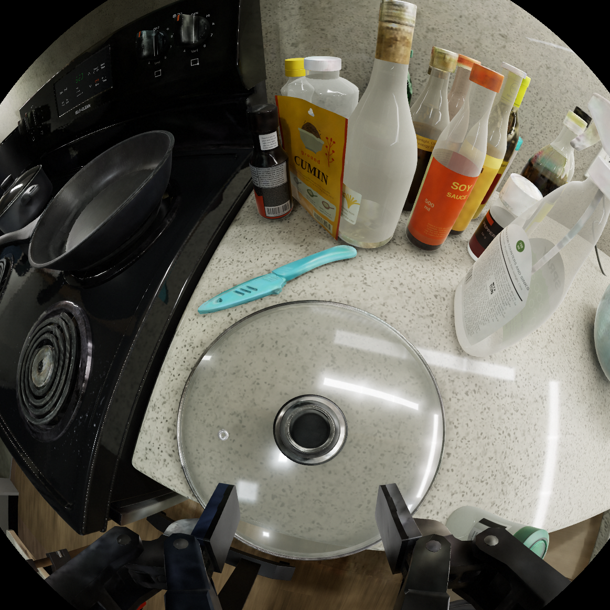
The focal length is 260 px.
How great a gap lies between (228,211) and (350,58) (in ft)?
1.10

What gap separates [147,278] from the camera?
25.5 cm

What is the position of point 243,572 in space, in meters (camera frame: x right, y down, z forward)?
(-0.217, 0.906, 0.518)

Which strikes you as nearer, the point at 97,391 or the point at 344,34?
the point at 97,391

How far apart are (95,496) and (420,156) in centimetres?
53.6

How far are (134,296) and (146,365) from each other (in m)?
0.08

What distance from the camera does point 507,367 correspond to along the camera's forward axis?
240 millimetres

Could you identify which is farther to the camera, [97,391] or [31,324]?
[31,324]

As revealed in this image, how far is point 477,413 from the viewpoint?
0.22 meters

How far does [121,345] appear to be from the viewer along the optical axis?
208mm

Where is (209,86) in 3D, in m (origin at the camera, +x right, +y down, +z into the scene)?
(-0.140, -0.321, 0.264)

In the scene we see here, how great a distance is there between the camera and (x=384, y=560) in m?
0.67

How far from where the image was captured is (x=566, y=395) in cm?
21.0

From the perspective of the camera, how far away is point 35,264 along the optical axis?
192 millimetres

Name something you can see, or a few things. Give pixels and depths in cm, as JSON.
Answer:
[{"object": "blue knife", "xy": [265, 285], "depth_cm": 29.0}, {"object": "frosted glass bottle", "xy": [389, 160], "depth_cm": 20.7}, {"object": "clear spray bottle", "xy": [484, 317], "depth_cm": 20.6}, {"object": "sauce bottle", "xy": [451, 194], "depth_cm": 23.2}, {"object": "clear glass pan lid", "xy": [257, 416], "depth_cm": 20.3}]

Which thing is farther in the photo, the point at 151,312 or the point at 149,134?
the point at 149,134

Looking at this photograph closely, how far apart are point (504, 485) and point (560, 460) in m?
0.11

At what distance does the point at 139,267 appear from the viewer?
0.26 meters
